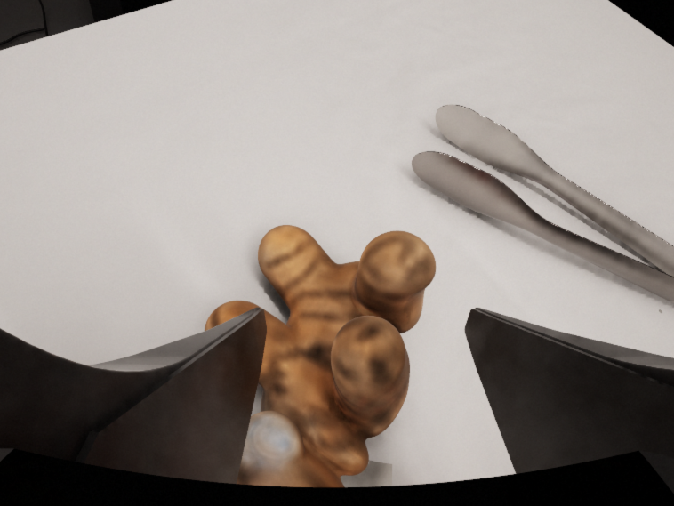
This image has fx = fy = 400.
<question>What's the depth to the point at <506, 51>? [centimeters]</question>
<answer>36.9cm.</answer>
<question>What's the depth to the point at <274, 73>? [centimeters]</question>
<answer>29.0cm.</answer>
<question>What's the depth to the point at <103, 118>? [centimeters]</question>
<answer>24.2cm.</answer>
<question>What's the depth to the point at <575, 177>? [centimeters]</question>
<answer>31.8cm.</answer>
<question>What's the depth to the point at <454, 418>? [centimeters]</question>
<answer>22.0cm.</answer>
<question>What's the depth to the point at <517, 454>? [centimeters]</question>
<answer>10.7cm.</answer>
